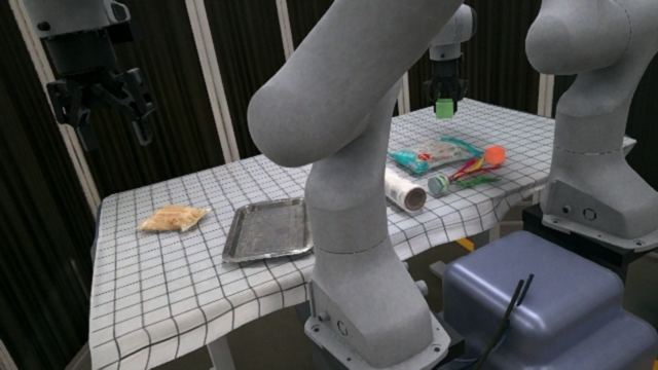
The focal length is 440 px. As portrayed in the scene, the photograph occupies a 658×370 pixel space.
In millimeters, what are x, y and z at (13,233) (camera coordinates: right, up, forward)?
(-947, -147, 1322)

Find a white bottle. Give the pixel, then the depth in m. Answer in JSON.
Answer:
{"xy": [414, 199], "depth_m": 0.968}

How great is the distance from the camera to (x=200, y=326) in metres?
0.765

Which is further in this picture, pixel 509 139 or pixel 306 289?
pixel 509 139

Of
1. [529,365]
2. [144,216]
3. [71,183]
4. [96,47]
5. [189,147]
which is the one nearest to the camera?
[96,47]

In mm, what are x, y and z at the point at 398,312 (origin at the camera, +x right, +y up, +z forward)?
(90, -165, 568)

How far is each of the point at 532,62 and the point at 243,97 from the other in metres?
1.294

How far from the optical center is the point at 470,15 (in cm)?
115.2

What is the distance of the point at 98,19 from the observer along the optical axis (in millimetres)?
562

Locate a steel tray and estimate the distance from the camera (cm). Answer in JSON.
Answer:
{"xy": [252, 220], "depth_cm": 104.2}

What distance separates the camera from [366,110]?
0.476 m

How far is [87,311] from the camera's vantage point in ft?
5.227

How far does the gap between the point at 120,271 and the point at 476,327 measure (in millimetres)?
707

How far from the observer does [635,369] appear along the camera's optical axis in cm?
64.9

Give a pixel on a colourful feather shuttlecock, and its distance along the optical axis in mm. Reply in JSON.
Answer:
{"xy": [435, 183], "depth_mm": 1025}

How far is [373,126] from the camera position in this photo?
55.7 centimetres

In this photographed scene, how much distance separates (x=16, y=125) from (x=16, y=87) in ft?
0.387

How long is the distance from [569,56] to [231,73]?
4.353ft

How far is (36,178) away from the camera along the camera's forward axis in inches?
55.42

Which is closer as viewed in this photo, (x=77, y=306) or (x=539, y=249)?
(x=539, y=249)
